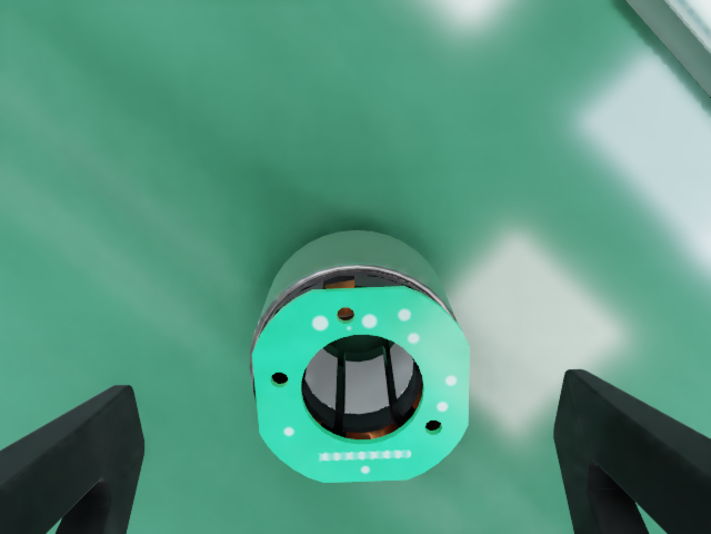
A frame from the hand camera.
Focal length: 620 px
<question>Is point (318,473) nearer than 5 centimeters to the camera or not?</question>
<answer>No.</answer>
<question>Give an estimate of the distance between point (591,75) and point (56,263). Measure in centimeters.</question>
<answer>Best guess: 13.7 centimeters.</answer>
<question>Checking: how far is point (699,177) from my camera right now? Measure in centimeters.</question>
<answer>Around 15.1 centimeters.</answer>
